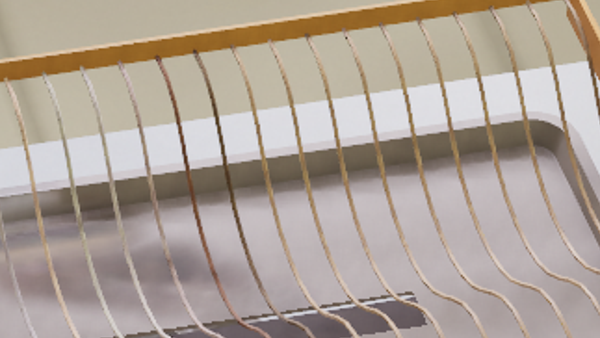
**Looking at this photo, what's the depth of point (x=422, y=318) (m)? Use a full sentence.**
Seen from the camera, point (x=422, y=318) lies at a depth of 2.41 m.

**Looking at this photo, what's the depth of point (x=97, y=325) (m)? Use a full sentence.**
Seen from the camera, point (x=97, y=325) lies at a depth of 2.40 m.

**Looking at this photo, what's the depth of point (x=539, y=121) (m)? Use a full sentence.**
Seen from the camera, point (x=539, y=121) lies at a depth of 2.50 m.

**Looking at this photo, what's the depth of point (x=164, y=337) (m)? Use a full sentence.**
Seen from the camera, point (x=164, y=337) lies at a depth of 2.34 m.

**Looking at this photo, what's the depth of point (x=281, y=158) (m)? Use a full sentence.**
Seen from the camera, point (x=281, y=158) lies at a depth of 2.48 m.

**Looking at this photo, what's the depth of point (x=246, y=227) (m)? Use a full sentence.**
Seen from the camera, point (x=246, y=227) lies at a depth of 2.46 m.

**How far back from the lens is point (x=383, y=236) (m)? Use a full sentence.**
Measured from the camera, point (x=383, y=236) is 2.45 m away.

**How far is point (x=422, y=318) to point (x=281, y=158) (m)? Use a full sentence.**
The Euclidean distance from point (x=422, y=318) to point (x=281, y=158) measures 0.12 m.

